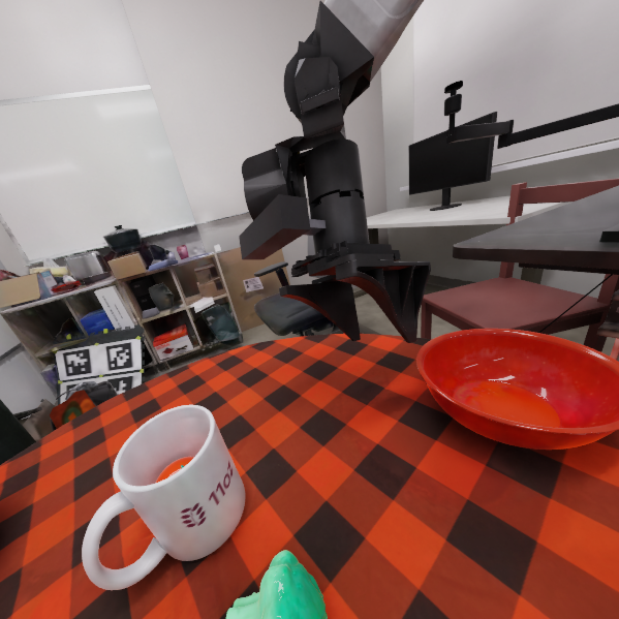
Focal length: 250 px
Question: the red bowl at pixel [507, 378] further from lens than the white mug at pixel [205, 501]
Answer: yes

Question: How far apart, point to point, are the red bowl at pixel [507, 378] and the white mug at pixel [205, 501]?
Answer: 357 millimetres

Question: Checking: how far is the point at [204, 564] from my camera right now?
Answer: 181 millimetres

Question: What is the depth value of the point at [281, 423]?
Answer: 313 millimetres

